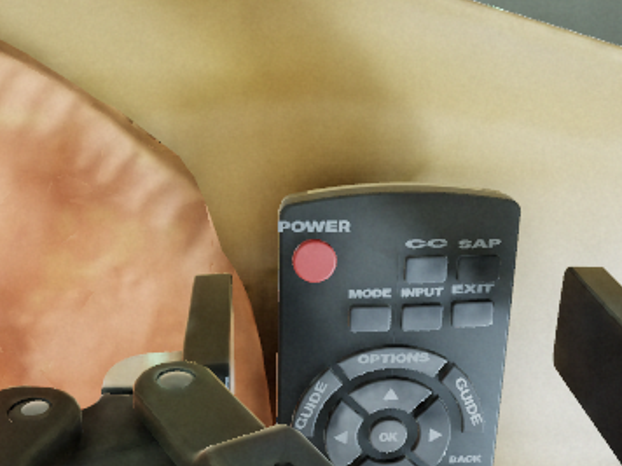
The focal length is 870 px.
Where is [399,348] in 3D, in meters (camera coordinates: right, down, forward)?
(0.018, 0.023, 0.176)

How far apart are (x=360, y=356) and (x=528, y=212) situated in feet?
0.17

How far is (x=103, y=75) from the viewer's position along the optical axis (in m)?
0.18

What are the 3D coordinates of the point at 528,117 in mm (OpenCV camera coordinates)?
(46, -24, 189)

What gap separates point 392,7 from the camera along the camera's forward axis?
0.18 meters

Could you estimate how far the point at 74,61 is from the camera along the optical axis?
0.579ft

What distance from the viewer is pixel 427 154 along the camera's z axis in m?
0.19

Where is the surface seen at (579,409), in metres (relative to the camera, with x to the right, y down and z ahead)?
(0.064, 0.043, 0.214)

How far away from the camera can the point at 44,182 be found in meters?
0.18

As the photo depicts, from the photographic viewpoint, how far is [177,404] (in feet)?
0.37

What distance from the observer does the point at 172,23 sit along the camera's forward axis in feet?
0.58

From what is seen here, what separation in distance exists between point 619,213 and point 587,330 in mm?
52

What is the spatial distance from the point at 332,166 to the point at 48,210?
6.1cm

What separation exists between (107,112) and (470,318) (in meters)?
0.09

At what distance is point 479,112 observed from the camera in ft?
0.61

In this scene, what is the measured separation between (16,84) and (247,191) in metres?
0.05

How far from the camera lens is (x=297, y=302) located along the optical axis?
0.17 m

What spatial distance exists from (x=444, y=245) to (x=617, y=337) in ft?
0.13
